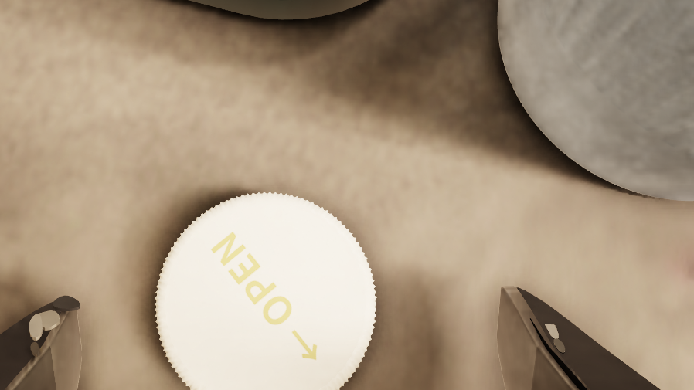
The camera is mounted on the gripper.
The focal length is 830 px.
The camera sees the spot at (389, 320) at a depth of 12.4 centimeters.
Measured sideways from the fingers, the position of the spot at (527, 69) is 3.3 centimeters right.
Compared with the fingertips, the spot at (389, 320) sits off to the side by 1.4 centimeters right.
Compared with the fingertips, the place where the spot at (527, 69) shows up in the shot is higher.
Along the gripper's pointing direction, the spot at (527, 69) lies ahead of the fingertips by 2.2 centimeters.
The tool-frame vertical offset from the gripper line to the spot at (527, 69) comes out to 2.9 centimeters up.
